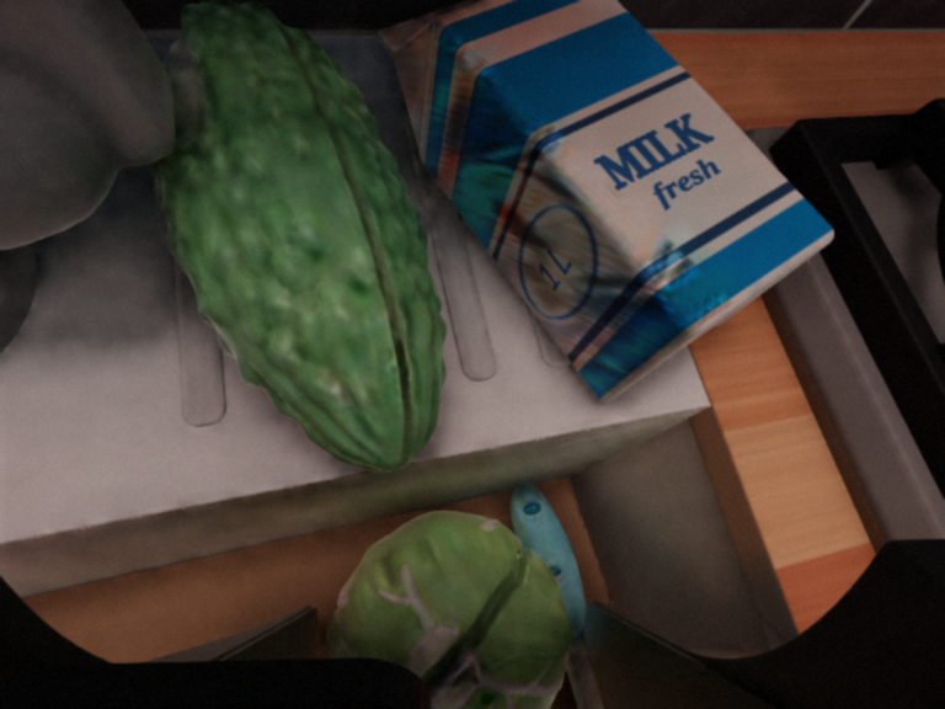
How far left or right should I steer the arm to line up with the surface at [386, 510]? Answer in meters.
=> Left: 0.020 m.
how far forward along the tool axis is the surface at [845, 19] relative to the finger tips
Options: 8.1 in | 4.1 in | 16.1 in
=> 4.1 in
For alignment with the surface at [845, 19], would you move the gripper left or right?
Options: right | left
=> right
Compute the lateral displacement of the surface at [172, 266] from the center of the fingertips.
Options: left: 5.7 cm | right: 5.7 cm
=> left: 5.7 cm
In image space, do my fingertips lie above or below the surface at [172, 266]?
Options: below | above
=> below
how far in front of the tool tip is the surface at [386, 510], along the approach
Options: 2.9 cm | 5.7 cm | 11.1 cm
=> 2.9 cm
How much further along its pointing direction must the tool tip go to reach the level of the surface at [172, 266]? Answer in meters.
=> 0.008 m.
